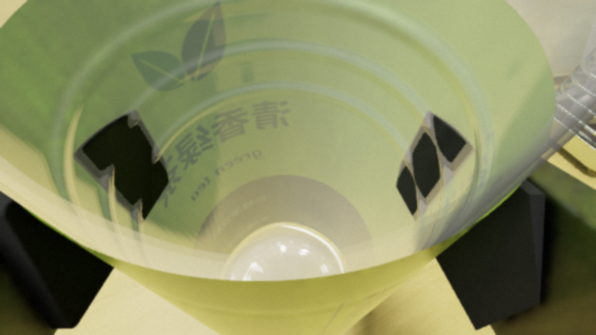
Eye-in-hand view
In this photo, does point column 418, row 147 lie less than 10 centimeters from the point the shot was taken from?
yes

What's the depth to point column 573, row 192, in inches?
Around 1.4 inches.

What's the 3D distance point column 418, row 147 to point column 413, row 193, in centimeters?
Approximately 1.1 centimeters.

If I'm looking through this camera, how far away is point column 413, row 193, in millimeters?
About 69 millimeters.

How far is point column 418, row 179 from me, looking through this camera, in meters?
Approximately 0.067 meters.

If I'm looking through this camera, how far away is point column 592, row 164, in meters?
Depth: 0.232 meters.

